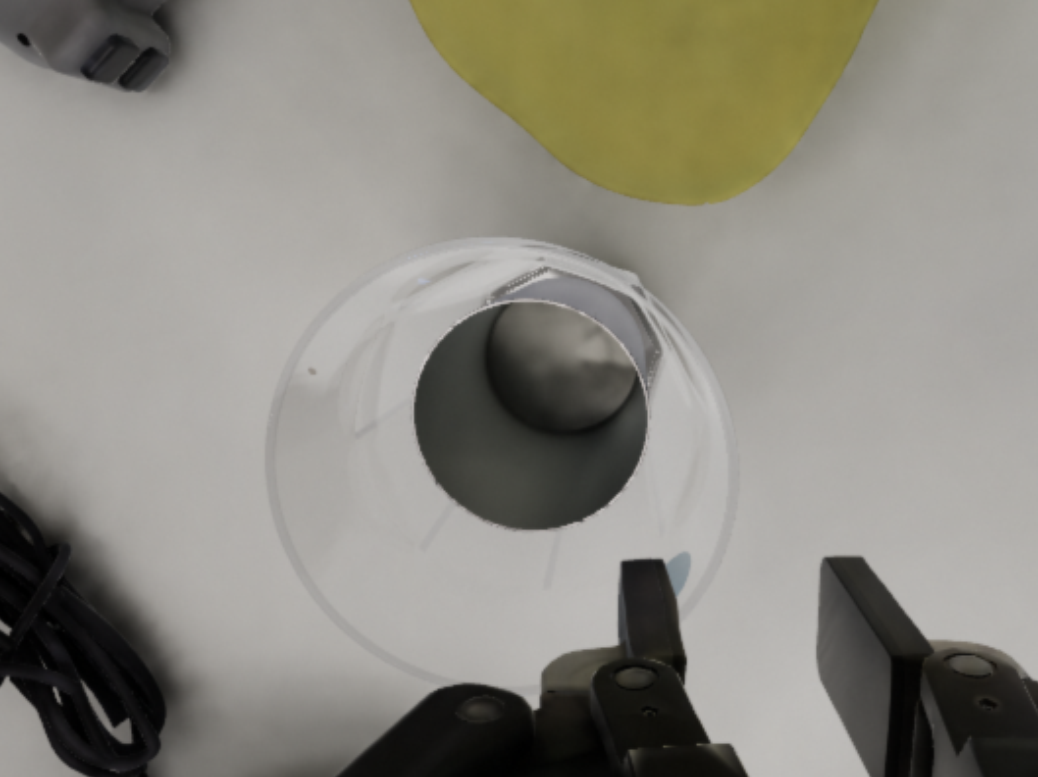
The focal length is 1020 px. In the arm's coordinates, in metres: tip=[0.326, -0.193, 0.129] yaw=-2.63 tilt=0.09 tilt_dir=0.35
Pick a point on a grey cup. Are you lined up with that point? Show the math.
Grey cup: at (570, 399)
Spot straight below the gripper: (703, 396)
Error right in the image ~ -0.045 m
Error up in the image ~ 0.001 m
Image right, in the arm's axes = (cos(yaw), sin(yaw)) = (cos(-2.63), sin(-2.63)) = (-0.872, -0.490)
Image up, in the arm's axes = (-sin(yaw), cos(yaw)) = (0.490, -0.872)
Move = error right * image right + error up * image up = -0.045 * (-0.872, -0.490) + 0.001 * (0.490, -0.872) = (0.040, 0.021) m
New position = tip + move = (0.326, -0.193) + (0.040, 0.021) = (0.366, -0.172) m
Length of the move = sqrt(0.040**2 + 0.021**2) = 0.045 m
Lined up (within 0.02 m)? 0.045 >= 0.02, so no
